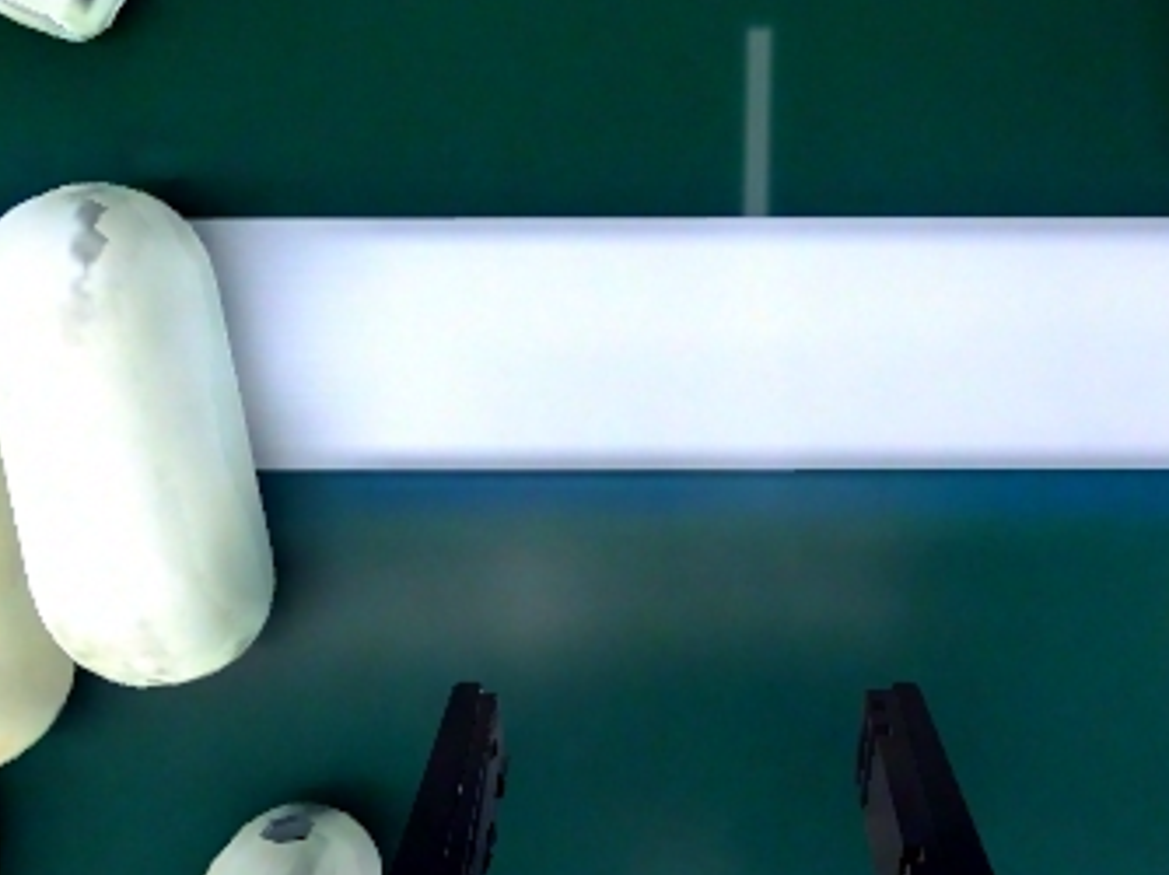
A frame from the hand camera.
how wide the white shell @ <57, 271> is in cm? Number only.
4.2
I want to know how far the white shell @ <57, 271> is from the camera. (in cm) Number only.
16.5
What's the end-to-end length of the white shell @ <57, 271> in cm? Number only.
8.9
